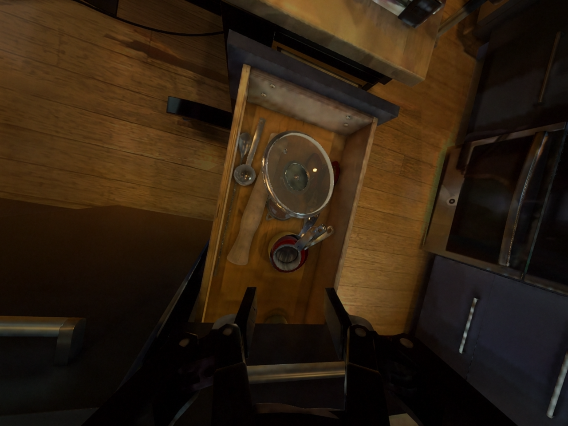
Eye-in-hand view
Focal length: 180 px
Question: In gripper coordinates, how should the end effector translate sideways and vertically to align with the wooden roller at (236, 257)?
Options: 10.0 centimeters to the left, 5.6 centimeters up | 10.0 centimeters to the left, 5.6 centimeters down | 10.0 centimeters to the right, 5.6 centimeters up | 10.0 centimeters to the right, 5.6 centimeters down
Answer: 10.0 centimeters to the left, 5.6 centimeters down

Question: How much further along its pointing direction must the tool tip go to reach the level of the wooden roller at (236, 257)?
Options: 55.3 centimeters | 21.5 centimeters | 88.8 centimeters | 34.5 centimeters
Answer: 21.5 centimeters

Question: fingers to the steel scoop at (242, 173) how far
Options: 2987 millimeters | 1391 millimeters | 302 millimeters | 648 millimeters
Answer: 302 millimeters

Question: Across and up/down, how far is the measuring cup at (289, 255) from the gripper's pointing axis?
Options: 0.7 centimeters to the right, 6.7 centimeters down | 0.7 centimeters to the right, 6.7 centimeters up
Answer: 0.7 centimeters to the right, 6.7 centimeters down

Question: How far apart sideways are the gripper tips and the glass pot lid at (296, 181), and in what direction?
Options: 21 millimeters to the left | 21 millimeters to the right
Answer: 21 millimeters to the right

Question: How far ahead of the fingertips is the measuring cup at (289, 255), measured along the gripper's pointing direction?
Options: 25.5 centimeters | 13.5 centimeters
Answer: 25.5 centimeters

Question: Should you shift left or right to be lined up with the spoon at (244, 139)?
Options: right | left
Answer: left

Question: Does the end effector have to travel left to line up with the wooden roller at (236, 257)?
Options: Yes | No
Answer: Yes

